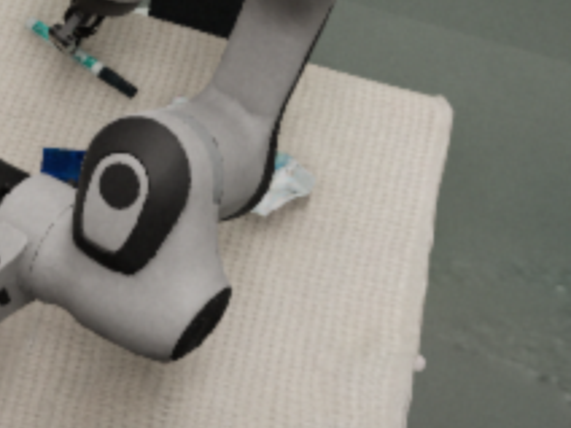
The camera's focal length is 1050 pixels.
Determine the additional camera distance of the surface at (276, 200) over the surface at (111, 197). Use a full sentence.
Along the optical axis, the surface at (276, 200) is offset behind the surface at (111, 197) by 35.0 cm.
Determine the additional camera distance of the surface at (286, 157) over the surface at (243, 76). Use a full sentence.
Along the optical axis, the surface at (286, 157) is offset behind the surface at (243, 76) by 32.2 cm.
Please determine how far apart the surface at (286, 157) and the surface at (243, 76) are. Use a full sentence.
The estimated distance from the surface at (243, 76) to the surface at (286, 157) is 32.7 cm.
